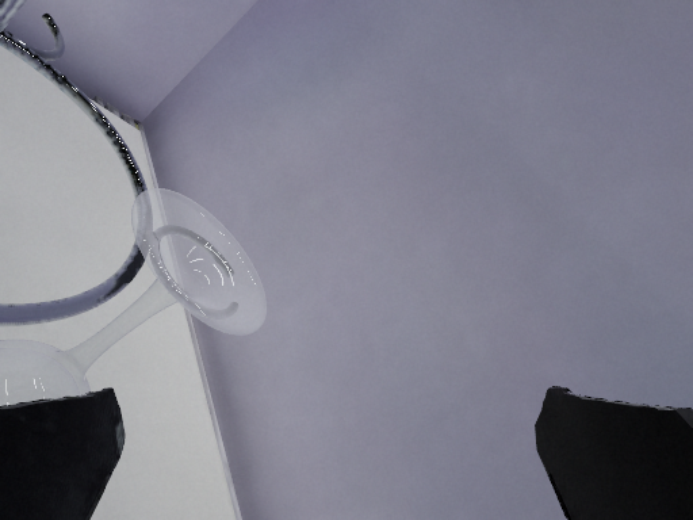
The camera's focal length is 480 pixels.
The depth of the clear wine glass at (180, 247) is 191 mm.
From the lens, the silver wine glass rack at (20, 49) is about 197 mm away.
The range from the camera to the spot at pixel (429, 207) is 473 mm.
The estimated depth of the spot at pixel (303, 222) from the camera is 558 mm.
A string stretched from the spot at pixel (45, 442) to the clear wine glass at (180, 247) would measure 123 mm.
